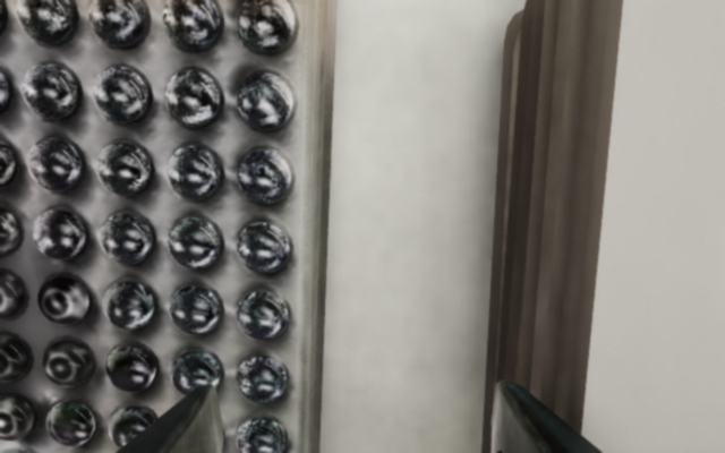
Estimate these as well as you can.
- need to line the fingers up with the point at (320, 263), which way, left or right?
- That's left.
- Compute the depth of the point at (320, 263) in camera coordinates. A rough figure will do.
- The camera is 0.15 m from the point at (320, 263).
- By how much should the gripper move forward to bring its tips level with the point at (142, 53)? A rough figure will do.
- That'd be 0.07 m.
- What is the vertical displacement of the point at (142, 53) from the gripper axis in the tool frame? A rough figure will do.
- The point at (142, 53) is 0.06 m up.
- find the forward offset of the point at (325, 276) from the fingertips along the gripper's axis
A rough figure will do.
- 0.06 m or so.
